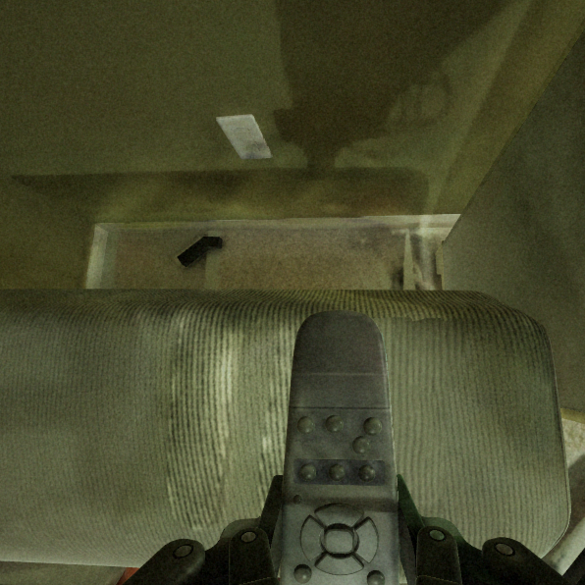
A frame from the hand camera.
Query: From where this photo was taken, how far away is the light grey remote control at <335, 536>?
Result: About 11 centimeters.
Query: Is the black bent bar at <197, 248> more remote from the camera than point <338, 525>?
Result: Yep.
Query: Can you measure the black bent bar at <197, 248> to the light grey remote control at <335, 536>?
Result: About 106 centimeters.
